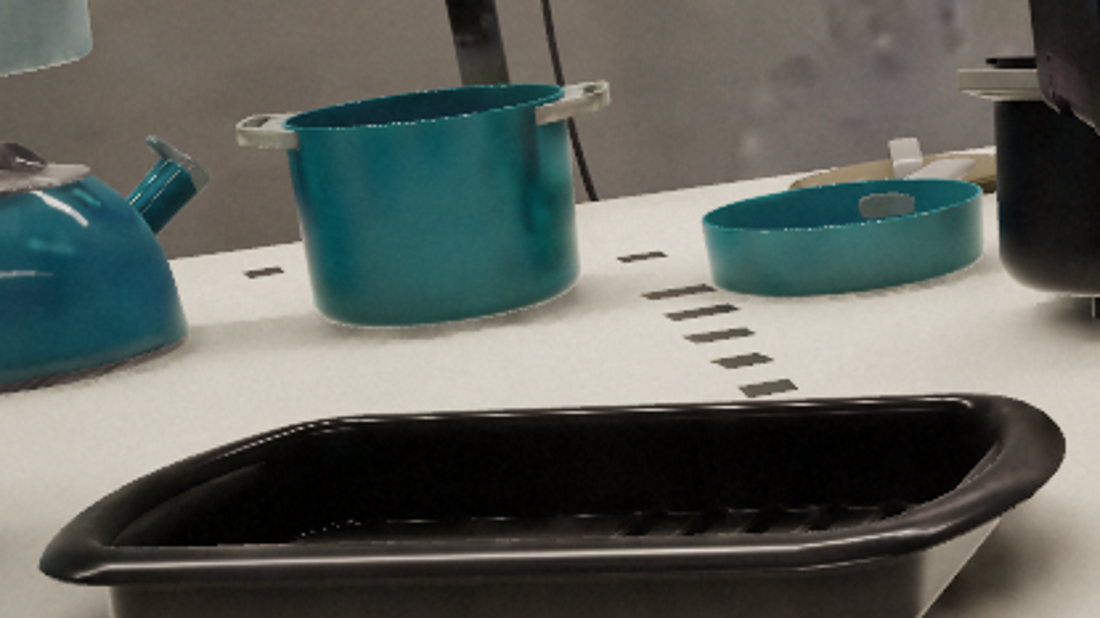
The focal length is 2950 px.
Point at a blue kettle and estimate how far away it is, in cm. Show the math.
Location: (46, 306)
Edges: (31, 191), (79, 381)
Apparent size = √((79 - 31)² + (381 - 191)²) = 196 px
Actual size ≈ 7.6 cm
Depth = focal length × actual size / apparent size = 2950 × 7.6 / 196 = 114.4 cm
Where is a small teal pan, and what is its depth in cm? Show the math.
Location: (828, 240)
Edges: (708, 265), (983, 211)
Apparent size = √((983 - 708)² + (265 - 211)²) = 280 px
Actual size ≈ 10.9 cm
Depth = focal length × actual size / apparent size = 2950 × 10.9 / 280 = 114.8 cm
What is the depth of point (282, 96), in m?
1.664
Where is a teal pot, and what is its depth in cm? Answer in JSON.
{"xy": [406, 181], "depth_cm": 112.4}
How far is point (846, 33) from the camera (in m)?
1.743
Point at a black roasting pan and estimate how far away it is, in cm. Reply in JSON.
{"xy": [610, 486], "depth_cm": 82.0}
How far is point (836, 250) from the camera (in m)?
1.115
